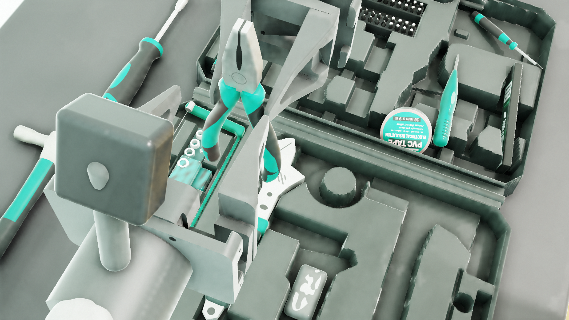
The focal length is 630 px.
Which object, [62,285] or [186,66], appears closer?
[62,285]

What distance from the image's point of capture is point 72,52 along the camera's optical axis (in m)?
0.72

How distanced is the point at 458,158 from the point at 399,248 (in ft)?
0.43

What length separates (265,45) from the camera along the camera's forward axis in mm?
479

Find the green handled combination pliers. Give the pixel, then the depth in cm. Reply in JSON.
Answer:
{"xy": [239, 50], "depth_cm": 37.5}

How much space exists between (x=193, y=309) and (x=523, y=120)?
415mm

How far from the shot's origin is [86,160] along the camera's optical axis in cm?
24.6

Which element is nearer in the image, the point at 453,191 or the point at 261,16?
the point at 261,16

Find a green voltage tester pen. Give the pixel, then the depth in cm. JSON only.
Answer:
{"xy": [443, 117], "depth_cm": 65.6}

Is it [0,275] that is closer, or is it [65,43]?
[0,275]

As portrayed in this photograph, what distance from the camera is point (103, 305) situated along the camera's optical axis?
0.936ft

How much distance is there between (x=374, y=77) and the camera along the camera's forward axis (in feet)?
2.34

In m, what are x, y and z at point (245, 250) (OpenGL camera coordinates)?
(-0.021, -0.049, -0.341)

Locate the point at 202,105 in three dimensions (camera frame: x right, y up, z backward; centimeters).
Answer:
(-8.6, 5.7, -66.1)

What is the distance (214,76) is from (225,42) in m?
0.03

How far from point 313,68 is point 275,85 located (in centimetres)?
5.2

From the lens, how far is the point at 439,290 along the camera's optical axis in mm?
566

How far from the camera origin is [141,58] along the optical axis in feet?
2.29

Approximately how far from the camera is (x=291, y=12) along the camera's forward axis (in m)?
0.44

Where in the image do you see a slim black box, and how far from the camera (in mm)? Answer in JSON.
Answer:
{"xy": [507, 125], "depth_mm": 668}
